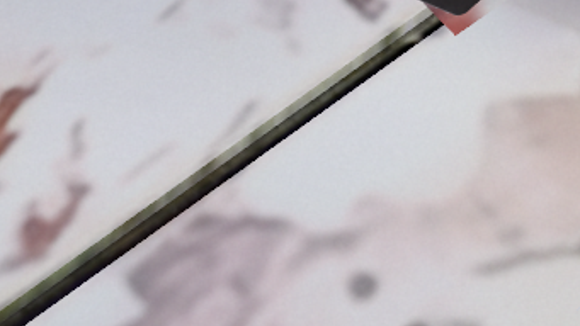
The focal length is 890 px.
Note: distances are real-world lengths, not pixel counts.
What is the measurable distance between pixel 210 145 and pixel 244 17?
0.118ft

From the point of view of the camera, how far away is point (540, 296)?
0.152m

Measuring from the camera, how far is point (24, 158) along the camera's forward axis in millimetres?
190

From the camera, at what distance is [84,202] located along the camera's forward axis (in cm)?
18.1

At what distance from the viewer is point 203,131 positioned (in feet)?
0.614

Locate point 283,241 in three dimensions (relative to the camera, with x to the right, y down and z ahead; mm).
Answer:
(-1, 15, 167)

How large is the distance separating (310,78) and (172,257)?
50 mm

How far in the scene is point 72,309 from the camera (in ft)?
0.547

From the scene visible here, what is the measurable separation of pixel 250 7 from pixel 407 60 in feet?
0.136

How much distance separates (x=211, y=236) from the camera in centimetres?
17.0

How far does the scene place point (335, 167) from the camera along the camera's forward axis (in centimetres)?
17.4

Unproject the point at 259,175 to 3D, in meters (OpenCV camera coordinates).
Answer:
(-0.006, 0.002, 0.176)

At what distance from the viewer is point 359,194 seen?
0.557ft

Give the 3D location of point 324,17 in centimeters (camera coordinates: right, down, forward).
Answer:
(0.8, -3.3, 20.1)

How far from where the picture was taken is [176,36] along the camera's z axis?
0.204 m
